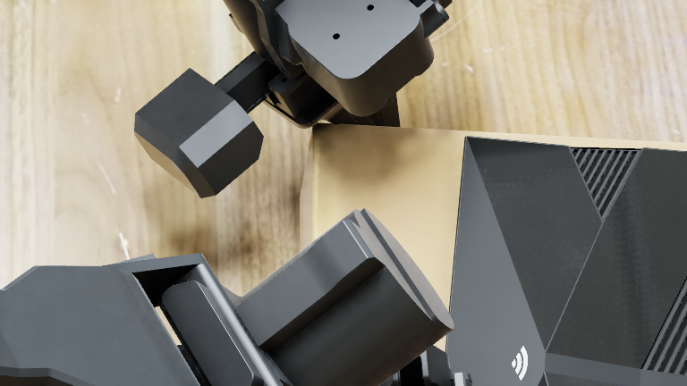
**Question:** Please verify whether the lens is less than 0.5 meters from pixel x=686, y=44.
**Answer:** no

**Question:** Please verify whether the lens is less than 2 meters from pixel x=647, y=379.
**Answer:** yes

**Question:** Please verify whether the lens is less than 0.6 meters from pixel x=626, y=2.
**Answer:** no

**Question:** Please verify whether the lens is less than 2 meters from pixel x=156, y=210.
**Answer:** yes

